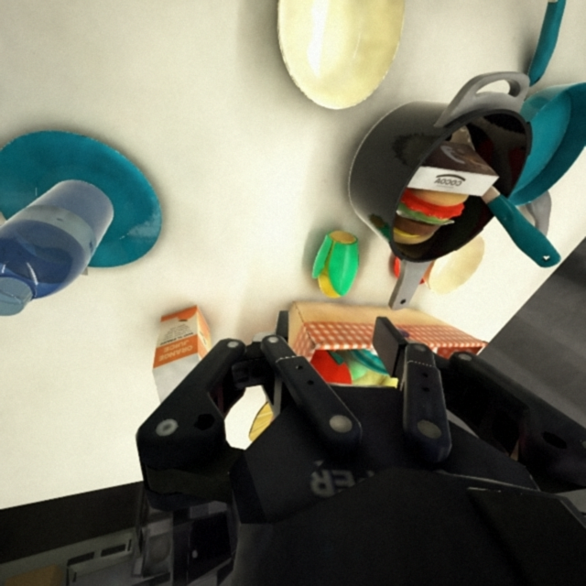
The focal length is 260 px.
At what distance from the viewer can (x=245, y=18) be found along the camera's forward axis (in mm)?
165

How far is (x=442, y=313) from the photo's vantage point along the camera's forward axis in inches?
17.17

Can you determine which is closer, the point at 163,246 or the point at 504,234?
the point at 163,246

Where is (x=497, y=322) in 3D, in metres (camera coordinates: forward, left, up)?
(0.519, -0.415, -0.060)

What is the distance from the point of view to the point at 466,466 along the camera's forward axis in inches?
2.71

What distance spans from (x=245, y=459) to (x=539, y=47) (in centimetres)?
36.7

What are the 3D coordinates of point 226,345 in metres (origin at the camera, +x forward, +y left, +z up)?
(0.116, 0.030, -0.024)

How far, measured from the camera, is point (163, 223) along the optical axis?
8.64 inches

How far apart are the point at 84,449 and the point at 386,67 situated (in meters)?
0.537

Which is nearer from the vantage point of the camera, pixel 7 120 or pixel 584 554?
pixel 584 554

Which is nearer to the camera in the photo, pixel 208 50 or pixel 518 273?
pixel 208 50

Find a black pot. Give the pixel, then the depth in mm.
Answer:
(369, 186), 203 mm

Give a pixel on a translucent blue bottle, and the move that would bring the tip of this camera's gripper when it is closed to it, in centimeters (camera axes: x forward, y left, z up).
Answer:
(60, 216), offset (-3.7, 15.0, 6.2)

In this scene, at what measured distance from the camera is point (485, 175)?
7.19 inches

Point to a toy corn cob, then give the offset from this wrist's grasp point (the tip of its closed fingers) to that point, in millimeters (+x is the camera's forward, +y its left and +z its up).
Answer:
(344, 265), offset (79, -26, 49)

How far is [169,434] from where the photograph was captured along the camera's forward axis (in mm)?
71

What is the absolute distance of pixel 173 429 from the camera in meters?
0.072

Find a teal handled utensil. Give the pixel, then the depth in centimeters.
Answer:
(532,239), 20.7 centimeters

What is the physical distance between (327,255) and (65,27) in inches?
8.93

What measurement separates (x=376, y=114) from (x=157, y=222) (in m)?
0.208

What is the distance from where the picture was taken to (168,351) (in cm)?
22.5
